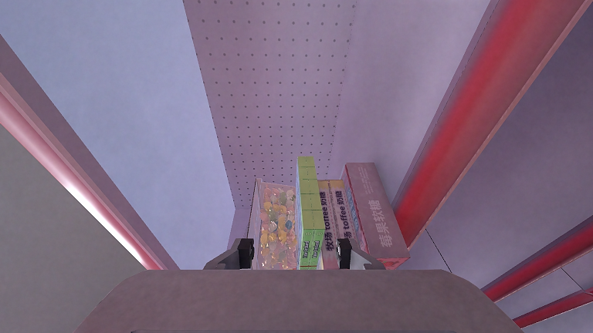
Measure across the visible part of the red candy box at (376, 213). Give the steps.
Actual span ≈ 4.5 cm
Endpoints: (353, 222), (391, 208)
Span in the image = √((391 − 353)² + (222 − 208)²) = 40 px
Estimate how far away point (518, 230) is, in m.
0.377
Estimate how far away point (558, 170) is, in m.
0.321
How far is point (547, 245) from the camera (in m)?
0.335
